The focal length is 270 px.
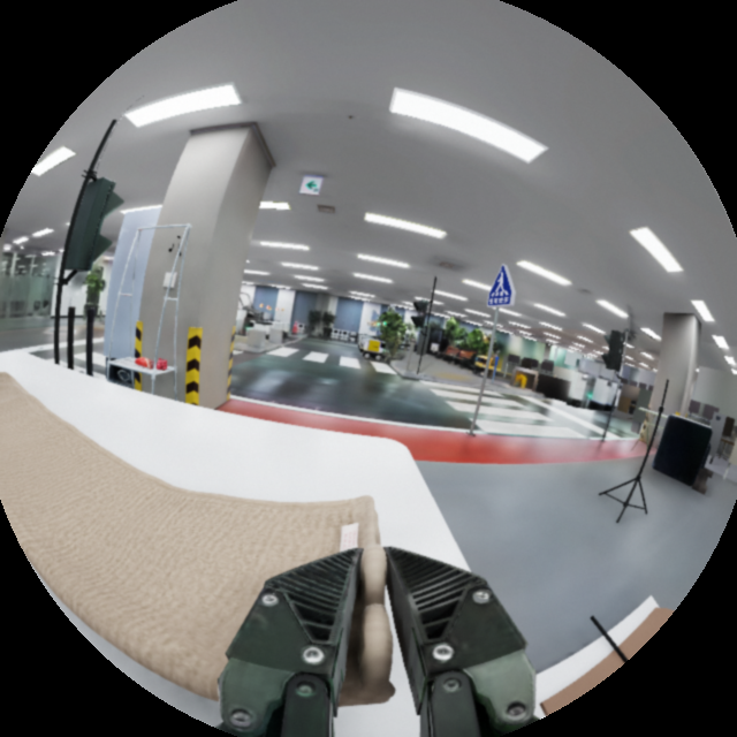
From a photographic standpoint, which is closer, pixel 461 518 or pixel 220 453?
pixel 220 453

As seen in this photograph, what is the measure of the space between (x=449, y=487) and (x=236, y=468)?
1773 millimetres

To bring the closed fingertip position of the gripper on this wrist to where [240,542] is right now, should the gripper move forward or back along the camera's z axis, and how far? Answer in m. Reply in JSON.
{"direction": "forward", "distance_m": 0.034}

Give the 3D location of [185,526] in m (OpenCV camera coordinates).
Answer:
(-0.133, 0.116, 0.141)

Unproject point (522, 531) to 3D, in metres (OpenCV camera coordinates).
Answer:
(0.917, 0.972, 1.219)

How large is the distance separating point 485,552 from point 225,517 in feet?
4.64

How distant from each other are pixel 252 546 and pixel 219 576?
1.29 inches

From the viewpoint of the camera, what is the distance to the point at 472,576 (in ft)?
0.22

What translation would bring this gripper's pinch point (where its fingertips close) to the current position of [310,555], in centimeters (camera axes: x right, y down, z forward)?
(-3.7, 2.8, 3.2)

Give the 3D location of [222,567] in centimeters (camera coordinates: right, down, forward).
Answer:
(-8.7, 11.8, 11.3)

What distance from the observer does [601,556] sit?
86.4 centimetres

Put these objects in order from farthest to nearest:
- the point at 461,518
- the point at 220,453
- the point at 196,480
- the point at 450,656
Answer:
the point at 461,518 → the point at 220,453 → the point at 196,480 → the point at 450,656

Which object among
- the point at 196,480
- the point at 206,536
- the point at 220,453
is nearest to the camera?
the point at 206,536

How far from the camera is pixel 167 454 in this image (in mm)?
250

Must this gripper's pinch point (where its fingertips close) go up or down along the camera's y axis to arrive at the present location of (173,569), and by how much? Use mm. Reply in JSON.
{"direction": "down", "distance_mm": 36}

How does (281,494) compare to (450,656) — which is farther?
(281,494)

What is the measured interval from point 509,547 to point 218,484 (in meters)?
1.51

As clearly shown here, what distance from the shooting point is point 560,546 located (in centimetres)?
103.8

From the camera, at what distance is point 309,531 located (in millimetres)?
159

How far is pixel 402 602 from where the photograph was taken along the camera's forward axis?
0.06 meters

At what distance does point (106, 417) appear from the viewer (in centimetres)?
26.5

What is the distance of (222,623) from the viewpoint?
0.245 feet

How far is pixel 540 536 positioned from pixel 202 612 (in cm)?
178.1

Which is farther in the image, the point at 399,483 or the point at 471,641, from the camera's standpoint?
the point at 399,483

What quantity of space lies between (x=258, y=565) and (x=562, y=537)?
1846mm

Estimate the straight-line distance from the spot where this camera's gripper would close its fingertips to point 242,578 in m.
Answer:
0.08

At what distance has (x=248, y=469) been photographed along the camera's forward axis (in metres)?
0.28
